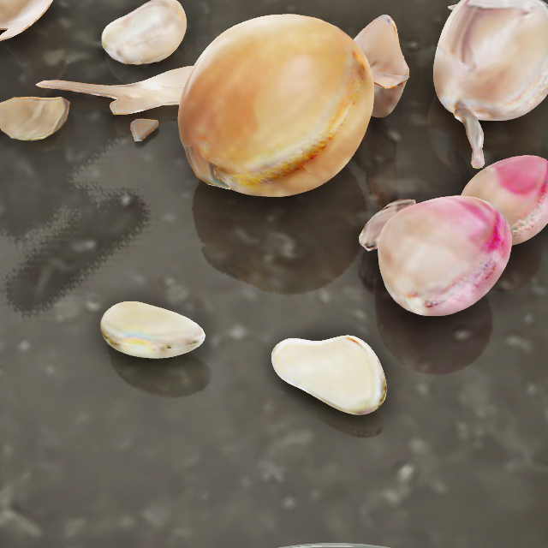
What's the depth of the peeled cream garlic clove at 348,373 in this frame in inches? Roughly is fine. Number only.
Answer:
12
Work out how far the small vegetable skin at 385,61 is from the camera's viewpoint. I need it in inches. Roughly is fine. Number only.
Answer:
14
how far is the large pink garlic clove at 457,240 from the peeled cream garlic clove at 348,373 in real life
I need it in inches. Roughly is fine. Number only.
Answer:
2
Please determine how far apart the small vegetable skin at 385,61 and point 98,282 are. I need it in inches. Roughly is fine. Number only.
Answer:
4
What distance is point 313,271 from the camera at in inches? Roughly is fine. Number only.
Answer:
14
How far off is the pale vegetable skin at 137,99 from point 314,367 in inches? Roughly is fine. Number only.
Answer:
5
How far are point 313,271 and the small onion skin scrap at 18,119 from each other in inches? Roughly is fine. Number only.
Answer:
4
quick check: the large pink garlic clove at 457,240 or the pale vegetable skin at 137,99 closer to cam?
Answer:
large pink garlic clove
